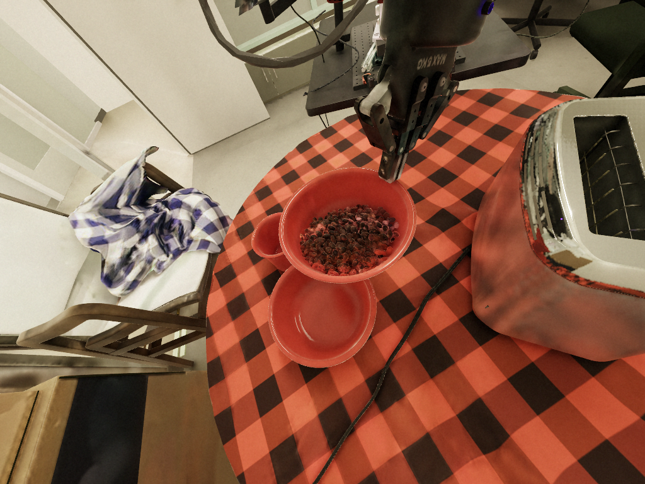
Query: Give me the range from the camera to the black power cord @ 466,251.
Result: The camera depth at the black power cord @ 466,251 is 14.0 in.
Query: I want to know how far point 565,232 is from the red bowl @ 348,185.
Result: Point 565,232 and the red bowl @ 348,185 are 8.6 in apart.
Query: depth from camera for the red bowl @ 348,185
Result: In camera coordinates, the red bowl @ 348,185 has a depth of 12.2 in.
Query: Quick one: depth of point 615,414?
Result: The z-distance from the camera to point 615,414 is 9.2 in.
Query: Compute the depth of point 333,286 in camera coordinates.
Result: The estimated depth of point 333,286 from the camera is 14.8 in.
